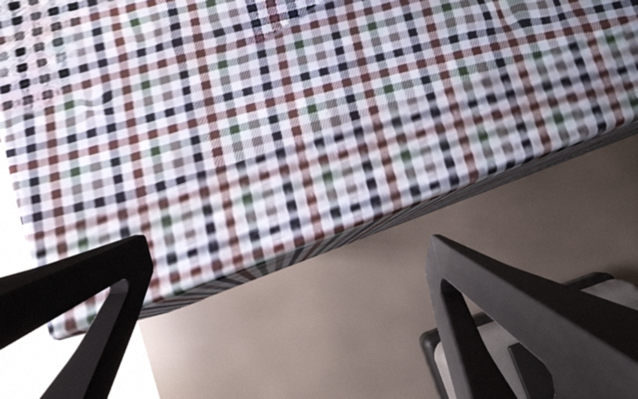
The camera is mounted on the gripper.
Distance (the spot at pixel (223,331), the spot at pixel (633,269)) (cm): 108.6
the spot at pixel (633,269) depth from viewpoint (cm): 97.3
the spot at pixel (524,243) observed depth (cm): 98.3
